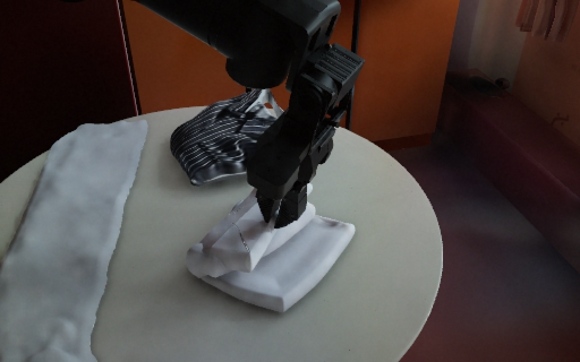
Question: How far from the surface at 485,113 is the folded white shirt seen at 221,256? Roughly is fine.
Answer: around 172 centimeters

Question: From where this photo was taken, how far away is the folded white shirt seen at 221,256? Roughly is fine.
Answer: around 76 centimeters

Question: Say which is more distant from the camera: the surface at 109,204 or the surface at 411,162.
Answer: the surface at 411,162

